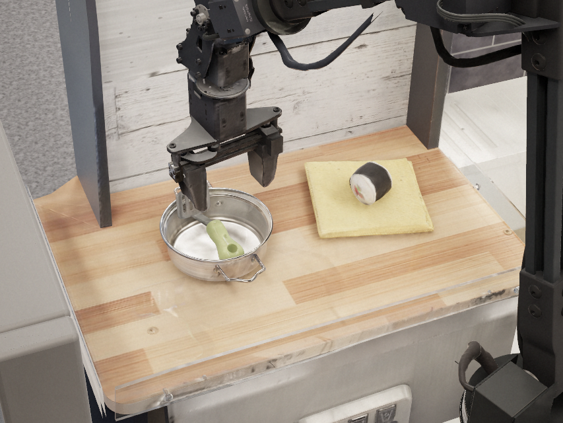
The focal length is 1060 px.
Question: What's the camera-distance offset of pixel x=4, y=81 beyond pixel x=119, y=201 in centimetres?
Answer: 125.7 centimetres

Question: What's the camera-distance offset of pixel x=500, y=249 beyond pixel x=1, y=203 in centimetres?
Answer: 33.2 centimetres

Question: What's the camera-distance offset of pixel x=237, y=209 beyond pixel x=474, y=22 in centimetres?
Answer: 44.2 centimetres

Question: Pixel x=59, y=223 is how far from pixel x=4, y=81 in centimetres?
Answer: 136.8 centimetres

Question: In this picture, how far from the camera is pixel x=59, y=223 in centimetres?
Answer: 95.7 centimetres

Question: How far do you reckon pixel x=1, y=203 is from pixel x=474, y=22 in centimetres?
Answer: 28.5 centimetres

